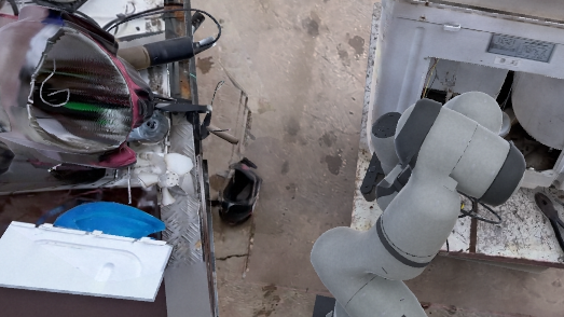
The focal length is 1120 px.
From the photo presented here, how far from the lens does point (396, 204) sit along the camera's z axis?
70.33 inches

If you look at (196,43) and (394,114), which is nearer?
(394,114)

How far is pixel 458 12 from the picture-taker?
1933 mm

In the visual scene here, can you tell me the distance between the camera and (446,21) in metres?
1.96

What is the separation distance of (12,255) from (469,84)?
103.1 cm

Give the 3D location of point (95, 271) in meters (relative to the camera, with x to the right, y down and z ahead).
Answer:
(-0.396, 0.239, 2.390)

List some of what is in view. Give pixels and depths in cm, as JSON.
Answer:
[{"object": "white lid", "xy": [126, 260], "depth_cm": 240.0}, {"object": "white fan blade", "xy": [180, 173], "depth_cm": 247.5}, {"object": "black pliers", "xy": [554, 218], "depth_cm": 255.9}, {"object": "bag", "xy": [82, 124], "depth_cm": 241.8}]

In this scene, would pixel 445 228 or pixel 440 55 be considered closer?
pixel 445 228

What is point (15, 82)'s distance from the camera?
229.4cm

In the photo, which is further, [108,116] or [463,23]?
[108,116]

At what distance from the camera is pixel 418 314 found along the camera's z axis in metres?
1.92

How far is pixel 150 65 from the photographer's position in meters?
2.56

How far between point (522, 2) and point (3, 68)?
1.07m

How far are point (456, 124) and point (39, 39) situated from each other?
3.088 ft

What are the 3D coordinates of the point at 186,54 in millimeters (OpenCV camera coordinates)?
(-218, -237, 2559)

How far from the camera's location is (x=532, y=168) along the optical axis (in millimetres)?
2447

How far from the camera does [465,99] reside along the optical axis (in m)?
1.85

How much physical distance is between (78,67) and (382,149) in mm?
678
